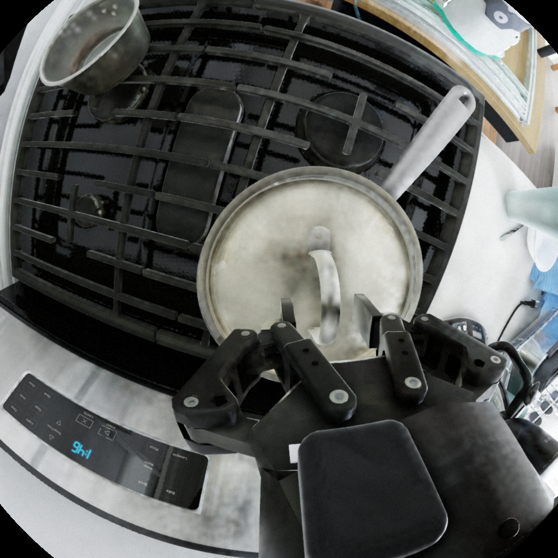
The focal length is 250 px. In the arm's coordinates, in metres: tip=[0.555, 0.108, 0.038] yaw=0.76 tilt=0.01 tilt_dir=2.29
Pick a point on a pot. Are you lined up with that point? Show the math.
Pot: at (411, 161)
Going straight down, the gripper lands at: (318, 296)
Offset right in the image ≈ 0.086 m
Offset up in the image ≈ 0.109 m
Image right, in the arm's axes = (cos(yaw), sin(yaw)) = (cos(0.76), sin(0.76)) = (0.725, 0.689)
Image up, in the arm's axes = (-sin(yaw), cos(yaw)) = (-0.689, 0.725)
Move = offset right × image right + offset up × image up = 0.086 × (0.725, 0.689) + 0.109 × (-0.689, 0.725) = (-0.013, 0.138) m
Goal = tip + move = (0.555, 0.108) + (-0.013, 0.138) = (0.542, 0.246) m
Length of the move = √((-0.013)² + 0.138²) = 0.139 m
Lined up (within 0.02 m)? 0.139 ≥ 0.02, so no
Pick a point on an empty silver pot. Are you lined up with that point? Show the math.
Empty silver pot: at (120, 55)
Going straight down, the gripper lands at: (318, 296)
Offset right in the image ≈ -0.197 m
Offset up in the image ≈ 0.276 m
Image right, in the arm's axes = (cos(yaw), sin(yaw)) = (cos(0.76), sin(0.76)) = (0.725, 0.689)
Image up, in the arm's axes = (-sin(yaw), cos(yaw)) = (-0.689, 0.725)
Move = offset right × image right + offset up × image up = -0.197 × (0.725, 0.689) + 0.276 × (-0.689, 0.725) = (-0.333, 0.064) m
Goal = tip + move = (0.555, 0.108) + (-0.333, 0.064) = (0.222, 0.172) m
Length of the move = √((-0.333)² + 0.064²) = 0.339 m
Lined up (within 0.02 m)? 0.339 ≥ 0.02, so no
